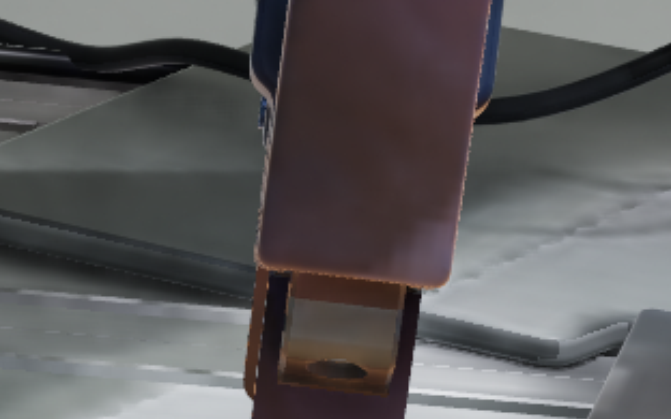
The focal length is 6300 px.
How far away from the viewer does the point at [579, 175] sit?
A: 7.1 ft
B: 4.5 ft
B
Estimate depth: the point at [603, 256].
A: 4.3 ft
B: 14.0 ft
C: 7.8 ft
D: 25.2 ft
A
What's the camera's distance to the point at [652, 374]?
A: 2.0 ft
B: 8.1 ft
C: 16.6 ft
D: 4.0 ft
D
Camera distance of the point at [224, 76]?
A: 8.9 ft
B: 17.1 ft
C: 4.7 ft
C
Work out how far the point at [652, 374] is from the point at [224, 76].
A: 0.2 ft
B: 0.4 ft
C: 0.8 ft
C
